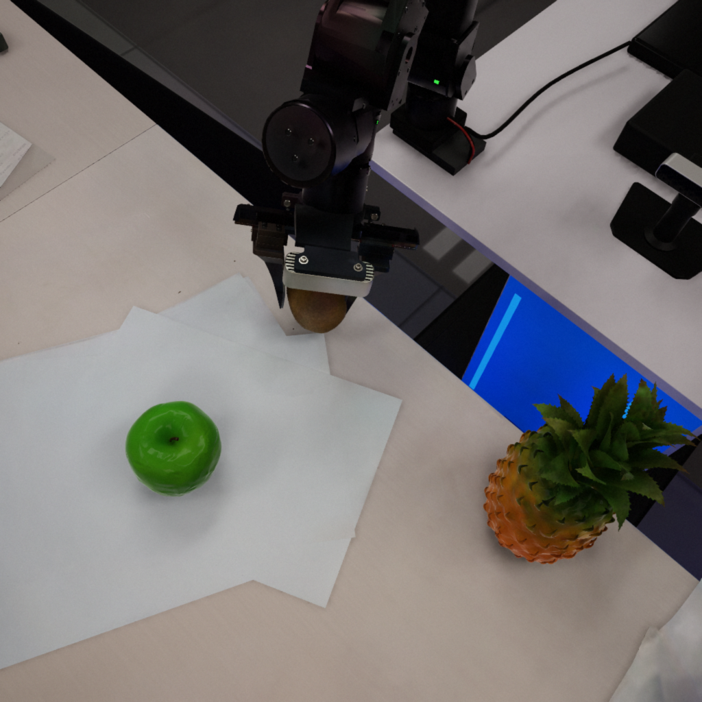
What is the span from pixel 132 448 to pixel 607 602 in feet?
1.407

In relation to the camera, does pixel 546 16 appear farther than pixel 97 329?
Yes

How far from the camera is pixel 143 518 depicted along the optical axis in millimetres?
583

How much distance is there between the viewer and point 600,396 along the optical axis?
0.452 m

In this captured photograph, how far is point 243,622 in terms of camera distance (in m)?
0.549

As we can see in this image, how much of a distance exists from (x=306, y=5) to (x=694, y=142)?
5.433 ft

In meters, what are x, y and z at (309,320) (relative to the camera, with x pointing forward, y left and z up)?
(0.625, 0.040, 0.029)

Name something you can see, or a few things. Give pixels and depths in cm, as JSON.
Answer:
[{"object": "green apple", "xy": [185, 449], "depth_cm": 54.4}, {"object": "white paper sheets", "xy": [370, 407], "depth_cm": 64.2}, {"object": "pineapple", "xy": [557, 493], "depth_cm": 47.3}]

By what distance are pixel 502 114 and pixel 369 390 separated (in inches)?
17.07

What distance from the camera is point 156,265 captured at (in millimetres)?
710

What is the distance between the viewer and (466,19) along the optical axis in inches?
25.63

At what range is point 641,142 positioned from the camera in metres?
0.785

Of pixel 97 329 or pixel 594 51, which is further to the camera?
pixel 594 51

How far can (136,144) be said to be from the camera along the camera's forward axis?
0.788 m

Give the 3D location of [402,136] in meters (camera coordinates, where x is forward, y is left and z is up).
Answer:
(0.810, -0.063, 0.266)

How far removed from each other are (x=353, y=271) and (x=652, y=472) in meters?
0.980

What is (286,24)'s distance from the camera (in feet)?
6.668

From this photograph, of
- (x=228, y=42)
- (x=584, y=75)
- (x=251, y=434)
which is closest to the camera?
(x=251, y=434)
